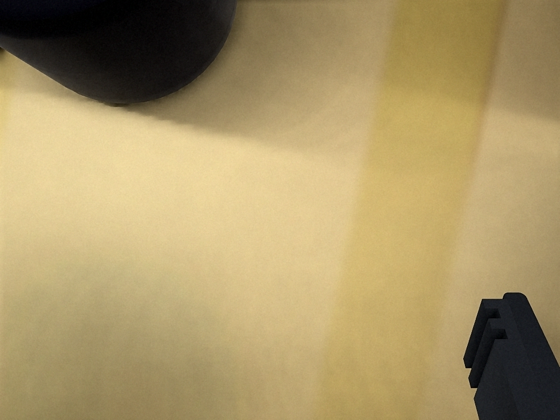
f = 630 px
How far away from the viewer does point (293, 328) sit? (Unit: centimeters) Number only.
25.1
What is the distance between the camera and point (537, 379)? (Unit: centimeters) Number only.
9.0
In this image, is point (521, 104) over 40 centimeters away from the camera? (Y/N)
N.
